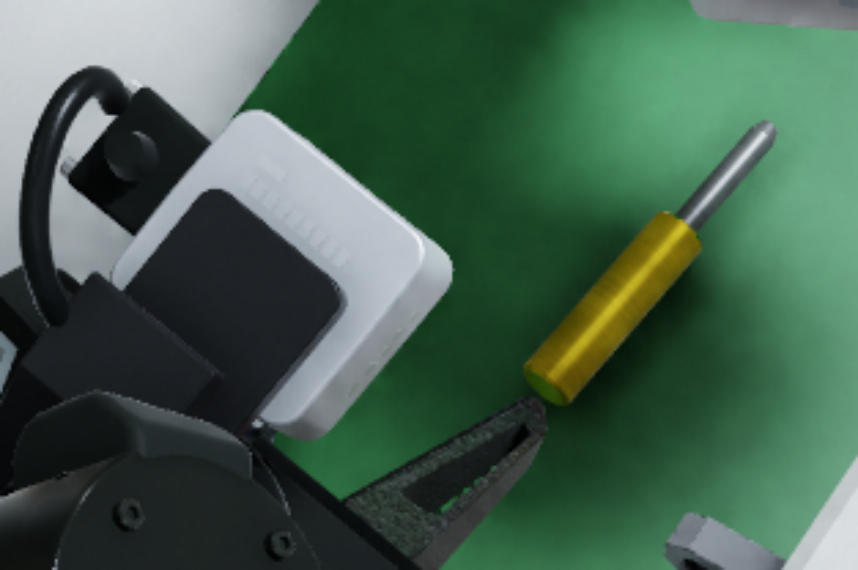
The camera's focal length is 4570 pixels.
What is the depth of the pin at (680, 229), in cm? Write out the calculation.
Real span ≈ 7.6 cm
Edge pixels: (540, 391), (772, 125)
Apparent span = √((772 − 540)² + (391 − 125)²) = 353 px
Depth = focal length × real span ÷ apparent span = 4570 × 7.6 ÷ 353 = 98.4 cm
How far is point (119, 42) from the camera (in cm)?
96.3
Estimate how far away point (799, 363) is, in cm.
93.5
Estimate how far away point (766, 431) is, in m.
0.93
